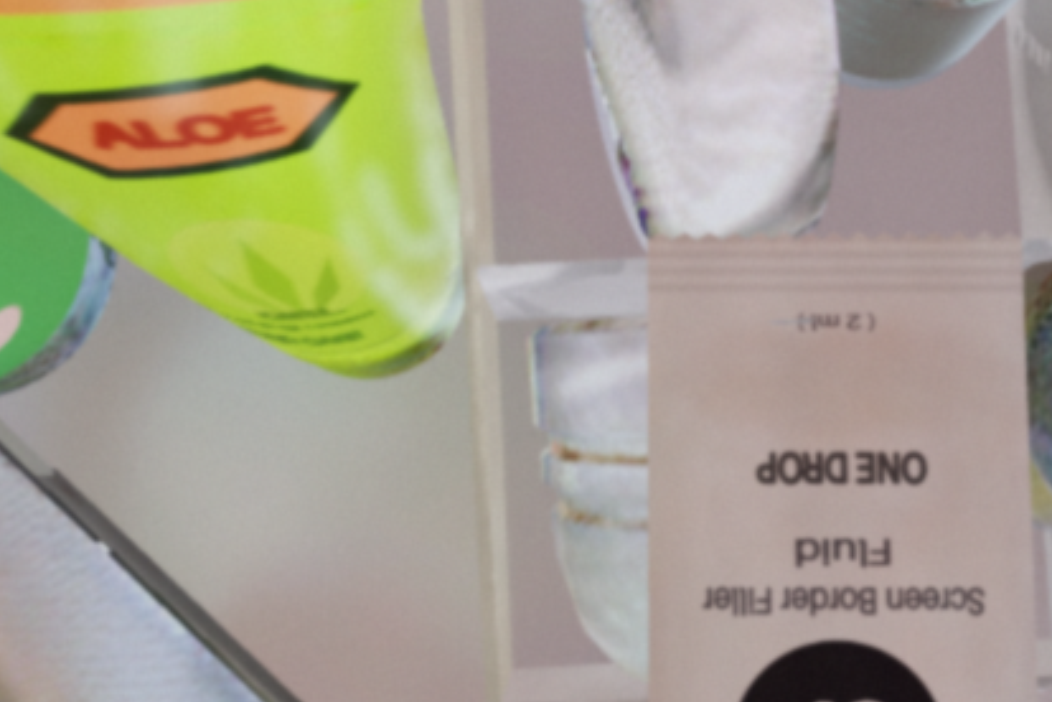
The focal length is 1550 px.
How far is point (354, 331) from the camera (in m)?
0.170
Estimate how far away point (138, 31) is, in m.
0.091
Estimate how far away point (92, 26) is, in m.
0.090
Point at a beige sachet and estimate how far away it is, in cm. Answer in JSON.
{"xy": [888, 446], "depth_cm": 15.8}
